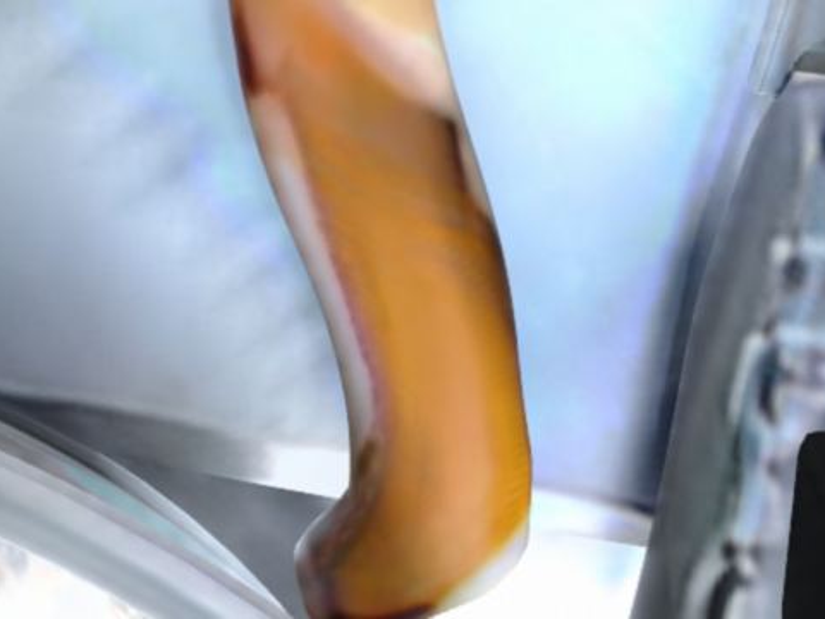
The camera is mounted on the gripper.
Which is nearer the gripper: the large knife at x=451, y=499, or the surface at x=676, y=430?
large knife at x=451, y=499
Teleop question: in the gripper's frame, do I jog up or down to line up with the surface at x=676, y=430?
down
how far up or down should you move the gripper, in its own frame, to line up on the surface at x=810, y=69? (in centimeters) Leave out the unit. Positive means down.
-2.0
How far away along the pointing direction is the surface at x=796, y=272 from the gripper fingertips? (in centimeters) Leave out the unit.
11.4
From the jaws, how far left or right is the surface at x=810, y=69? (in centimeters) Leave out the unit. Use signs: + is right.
7.4
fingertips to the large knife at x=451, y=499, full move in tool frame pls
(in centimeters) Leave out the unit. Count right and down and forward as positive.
[1.8, 4.8, 11.4]
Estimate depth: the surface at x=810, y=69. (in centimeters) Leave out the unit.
19.8
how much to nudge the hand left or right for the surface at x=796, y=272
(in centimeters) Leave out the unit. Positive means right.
7.1
